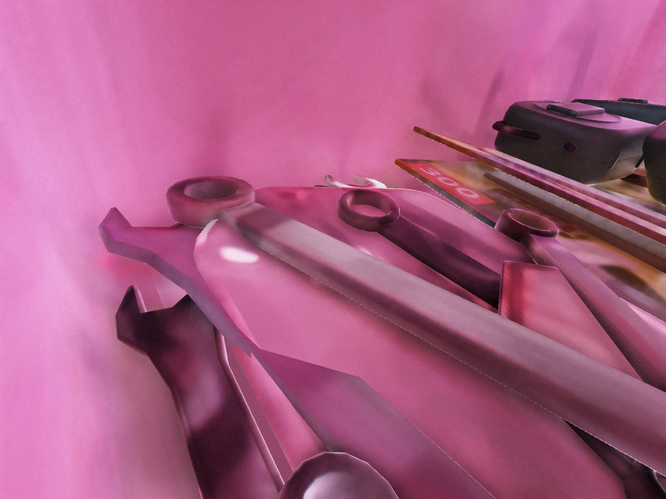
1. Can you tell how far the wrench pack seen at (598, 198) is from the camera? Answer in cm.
I'd estimate 14.3 cm.
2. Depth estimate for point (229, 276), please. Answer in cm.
7.2 cm or so.
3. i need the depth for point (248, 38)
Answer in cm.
11.2 cm or so.
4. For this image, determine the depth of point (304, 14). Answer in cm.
Looks like 11.9 cm.
